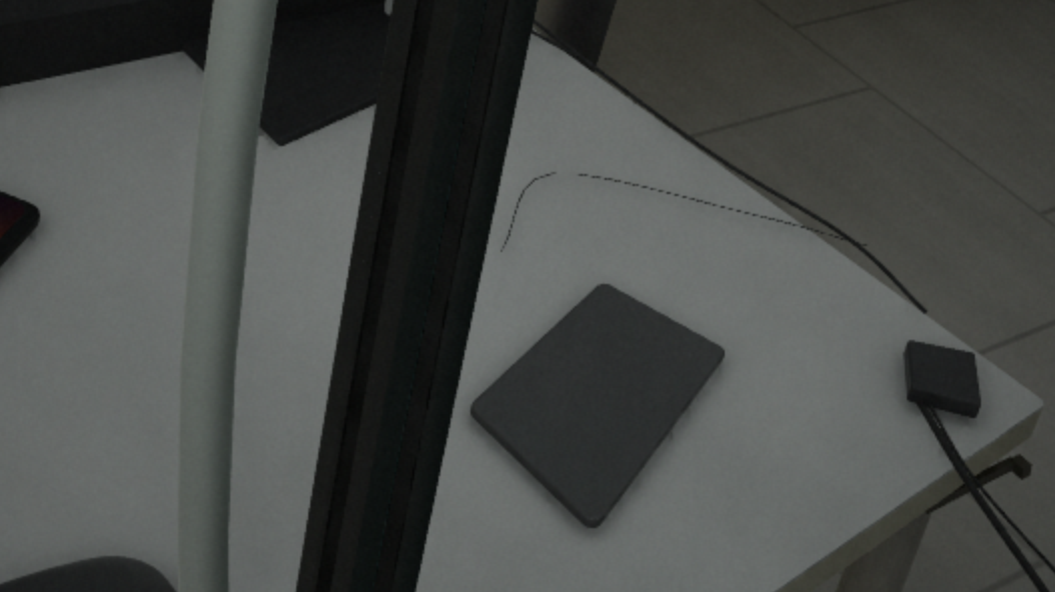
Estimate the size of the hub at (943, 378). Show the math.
Physical span ≈ 4.2 cm
Edges: (905, 371), (978, 386)
Span in the image = √((978 - 905)² + (386 - 371)²) = 75 px
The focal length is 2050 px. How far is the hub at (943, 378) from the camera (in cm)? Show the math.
Depth = focal length × physical span / span in the image = 2050 × 4.2 / 75 = 114.8 cm
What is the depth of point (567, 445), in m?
1.049
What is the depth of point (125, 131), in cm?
121.7
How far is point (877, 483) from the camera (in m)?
1.085
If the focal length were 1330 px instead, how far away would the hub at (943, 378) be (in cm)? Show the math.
Depth = focal length × physical span / span in the image = 1330 × 4.2 / 75 = 74.5 cm
